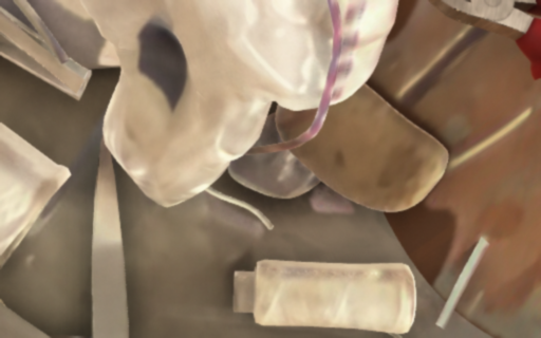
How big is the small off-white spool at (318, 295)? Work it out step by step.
Actual size ≈ 8.1 cm
Endpoints: (233, 294), (416, 298)
Apparent size = √((416 − 233)² + (298 − 294)²) = 183 px
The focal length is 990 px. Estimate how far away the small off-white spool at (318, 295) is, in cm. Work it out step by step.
Depth = focal length × actual size ÷ apparent size = 990 × 8.1 ÷ 183 = 43.8 cm
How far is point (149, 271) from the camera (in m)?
0.457
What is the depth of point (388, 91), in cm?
49.3
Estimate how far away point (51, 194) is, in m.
0.398
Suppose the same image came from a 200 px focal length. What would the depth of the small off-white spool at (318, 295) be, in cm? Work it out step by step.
Depth = focal length × actual size ÷ apparent size = 200 × 8.1 ÷ 183 = 8.9 cm
